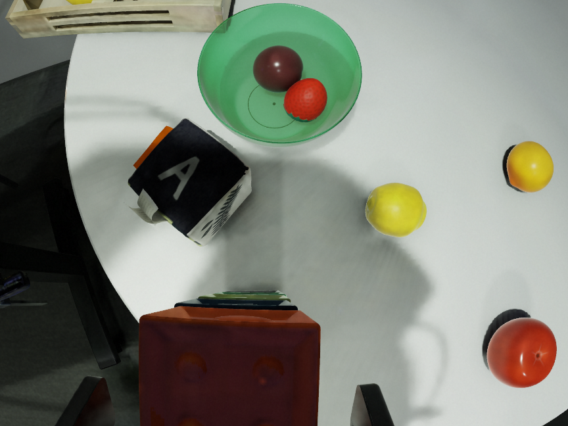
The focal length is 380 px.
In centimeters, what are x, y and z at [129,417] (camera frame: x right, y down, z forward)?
(-47.2, 64.6, 100.7)

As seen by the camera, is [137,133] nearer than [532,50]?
Yes

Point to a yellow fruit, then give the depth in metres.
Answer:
(529, 163), 0.360 metres

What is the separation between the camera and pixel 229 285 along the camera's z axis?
0.371 metres

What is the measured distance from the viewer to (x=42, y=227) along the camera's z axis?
3.602 feet

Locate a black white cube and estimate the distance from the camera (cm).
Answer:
[177, 182], 30.5 cm

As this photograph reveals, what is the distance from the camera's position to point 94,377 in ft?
0.345

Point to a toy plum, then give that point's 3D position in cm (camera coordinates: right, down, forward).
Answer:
[269, 70], at (-1.4, -14.1, 36.0)

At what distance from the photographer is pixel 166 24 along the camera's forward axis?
408 mm

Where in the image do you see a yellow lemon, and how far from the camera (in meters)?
(390,214), 0.341 meters

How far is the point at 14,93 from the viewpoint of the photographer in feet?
3.871

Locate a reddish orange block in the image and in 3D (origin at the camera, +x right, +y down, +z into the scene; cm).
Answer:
(209, 382), at (-2.2, 5.1, 10.6)

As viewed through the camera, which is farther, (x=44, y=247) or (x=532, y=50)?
(x=44, y=247)

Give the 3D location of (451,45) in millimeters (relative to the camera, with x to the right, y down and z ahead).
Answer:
(225, -220, 438)

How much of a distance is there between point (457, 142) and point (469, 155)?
2.1 cm

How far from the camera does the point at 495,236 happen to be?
394mm

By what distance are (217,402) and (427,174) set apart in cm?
36.2

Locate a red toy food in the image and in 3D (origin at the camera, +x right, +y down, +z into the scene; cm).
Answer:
(511, 364), at (22.3, 14.9, 30.7)

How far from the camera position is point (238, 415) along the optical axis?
10.5cm

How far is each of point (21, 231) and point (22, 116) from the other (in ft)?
1.451

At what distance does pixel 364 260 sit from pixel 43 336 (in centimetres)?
114.8

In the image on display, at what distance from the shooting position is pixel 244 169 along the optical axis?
0.313m

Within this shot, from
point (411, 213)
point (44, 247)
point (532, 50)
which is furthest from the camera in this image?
point (44, 247)
